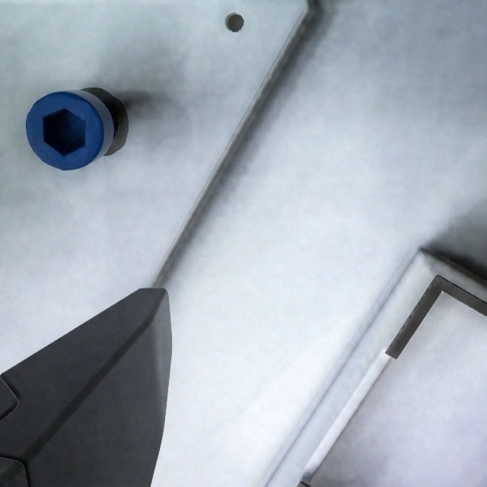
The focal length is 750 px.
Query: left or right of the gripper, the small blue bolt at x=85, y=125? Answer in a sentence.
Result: To bring the tool in line with the small blue bolt at x=85, y=125, nudge it left.
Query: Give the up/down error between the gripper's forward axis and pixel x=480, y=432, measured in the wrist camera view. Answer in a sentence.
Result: In the end effector frame, the vertical misalignment between the approach axis and pixel x=480, y=432 is 4 cm down.
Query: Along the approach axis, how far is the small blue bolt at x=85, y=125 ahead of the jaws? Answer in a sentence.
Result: Projected onto the approach axis, the distance from the fingertips to the small blue bolt at x=85, y=125 comes to 2 cm.
